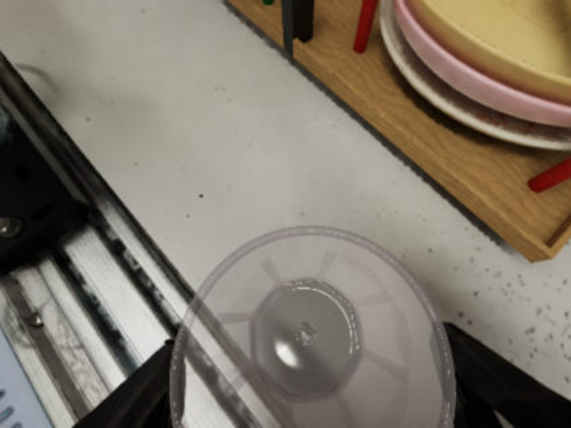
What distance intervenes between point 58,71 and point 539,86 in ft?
1.151

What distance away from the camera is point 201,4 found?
10.59 inches

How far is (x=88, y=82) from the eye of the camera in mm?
240

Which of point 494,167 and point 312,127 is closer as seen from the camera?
point 494,167

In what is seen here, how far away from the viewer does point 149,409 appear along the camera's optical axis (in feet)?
0.242

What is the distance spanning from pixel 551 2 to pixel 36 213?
35.2cm

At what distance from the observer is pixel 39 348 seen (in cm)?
16.4

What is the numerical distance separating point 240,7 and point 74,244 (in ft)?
0.731

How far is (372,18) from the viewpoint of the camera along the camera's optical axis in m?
0.171

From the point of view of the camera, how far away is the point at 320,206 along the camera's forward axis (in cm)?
18.8

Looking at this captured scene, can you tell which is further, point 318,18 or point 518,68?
point 318,18

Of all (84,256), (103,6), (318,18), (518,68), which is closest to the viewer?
(518,68)

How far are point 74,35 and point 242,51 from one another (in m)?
0.163

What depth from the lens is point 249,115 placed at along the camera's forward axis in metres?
0.219

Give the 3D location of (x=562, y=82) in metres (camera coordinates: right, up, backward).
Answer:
(0.117, 0.056, -0.102)

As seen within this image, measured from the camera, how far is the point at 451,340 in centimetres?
7.8

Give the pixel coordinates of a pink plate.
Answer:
(528, 104)

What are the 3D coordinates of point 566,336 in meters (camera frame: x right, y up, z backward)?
(0.173, -0.075, -0.150)
